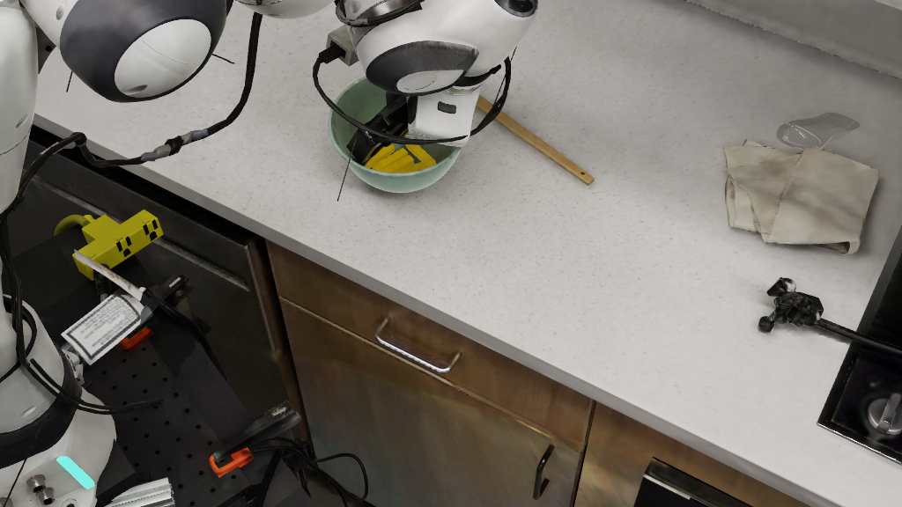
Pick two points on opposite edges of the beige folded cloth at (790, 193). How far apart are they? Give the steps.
True size ≈ 16.7 cm
Opposite edges: (725, 183), (868, 206)
Size in the image = √((868 − 725)² + (206 − 183)²) = 145 px
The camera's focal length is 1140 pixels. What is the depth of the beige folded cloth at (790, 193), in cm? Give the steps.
Distance from the camera = focal length × true size ÷ size in the image = 1140 × 16.7 ÷ 145 = 131.3 cm
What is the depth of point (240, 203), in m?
1.37
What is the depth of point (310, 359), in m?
1.63
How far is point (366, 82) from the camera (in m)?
1.37
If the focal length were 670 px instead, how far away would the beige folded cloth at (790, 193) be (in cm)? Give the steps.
Distance from the camera = focal length × true size ÷ size in the image = 670 × 16.7 ÷ 145 = 77.2 cm
